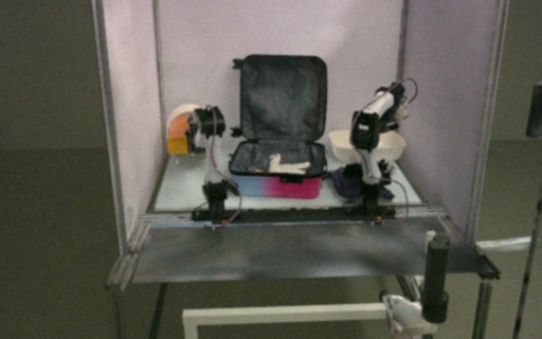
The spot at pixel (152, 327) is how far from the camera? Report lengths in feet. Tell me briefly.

Roughly 8.5 ft.

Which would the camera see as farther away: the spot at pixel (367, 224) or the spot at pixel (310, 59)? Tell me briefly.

The spot at pixel (310, 59), I'd say.

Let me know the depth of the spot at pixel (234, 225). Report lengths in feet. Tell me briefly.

Its depth is about 7.3 ft.

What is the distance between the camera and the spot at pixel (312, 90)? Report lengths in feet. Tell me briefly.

9.3 ft, roughly.

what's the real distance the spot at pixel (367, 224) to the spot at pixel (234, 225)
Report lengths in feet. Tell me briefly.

It comes to 1.7 ft.

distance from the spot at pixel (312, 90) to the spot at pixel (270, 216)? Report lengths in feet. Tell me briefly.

My estimate is 2.6 ft.

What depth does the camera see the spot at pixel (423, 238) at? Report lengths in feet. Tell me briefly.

Its depth is about 7.0 ft.

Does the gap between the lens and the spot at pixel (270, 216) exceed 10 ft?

No

